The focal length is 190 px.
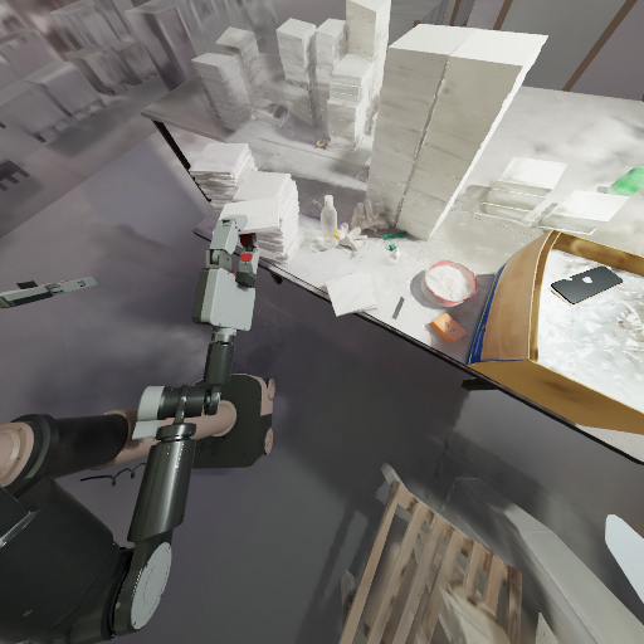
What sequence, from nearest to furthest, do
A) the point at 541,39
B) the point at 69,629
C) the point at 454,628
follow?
the point at 69,629, the point at 541,39, the point at 454,628

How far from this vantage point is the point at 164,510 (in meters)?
0.273

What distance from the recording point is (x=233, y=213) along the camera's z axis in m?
0.480

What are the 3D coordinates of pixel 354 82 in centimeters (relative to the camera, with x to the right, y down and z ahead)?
(14.9, -111.4, 87.4)

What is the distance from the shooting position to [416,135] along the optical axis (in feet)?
1.838

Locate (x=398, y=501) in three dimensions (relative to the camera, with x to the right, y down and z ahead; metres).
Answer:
(0.353, 0.831, 0.872)

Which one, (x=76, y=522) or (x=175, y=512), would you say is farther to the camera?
(x=175, y=512)

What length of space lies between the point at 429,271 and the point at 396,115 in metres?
0.481

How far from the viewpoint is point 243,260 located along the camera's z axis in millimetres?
476

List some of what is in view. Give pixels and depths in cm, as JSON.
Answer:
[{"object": "white tile", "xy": [257, 220], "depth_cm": 44.8}, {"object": "translucent plastic bottle", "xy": [330, 222], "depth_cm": 69.4}, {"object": "wooden pallet", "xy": [477, 549], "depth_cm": 78.9}]

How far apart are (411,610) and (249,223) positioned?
1511 millimetres

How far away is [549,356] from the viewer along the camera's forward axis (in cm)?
45.1

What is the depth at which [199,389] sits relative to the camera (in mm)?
374

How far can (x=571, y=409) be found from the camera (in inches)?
18.87

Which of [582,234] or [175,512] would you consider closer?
[175,512]

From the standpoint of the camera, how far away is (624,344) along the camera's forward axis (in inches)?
17.53

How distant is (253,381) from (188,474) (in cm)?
90.0

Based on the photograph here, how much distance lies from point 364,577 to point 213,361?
115.6 cm
